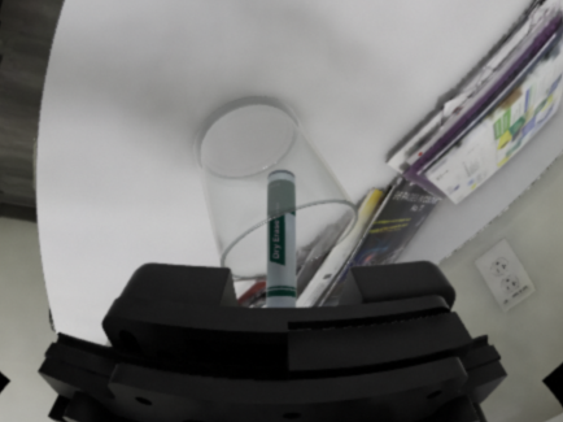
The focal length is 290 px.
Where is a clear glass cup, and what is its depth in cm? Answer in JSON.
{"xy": [234, 147], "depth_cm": 15.2}
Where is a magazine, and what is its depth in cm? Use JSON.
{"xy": [526, 74], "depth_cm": 21.3}
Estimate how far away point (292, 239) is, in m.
0.168
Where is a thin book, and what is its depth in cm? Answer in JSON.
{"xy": [492, 134], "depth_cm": 25.9}
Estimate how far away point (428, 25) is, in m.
0.178
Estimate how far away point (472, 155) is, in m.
0.281
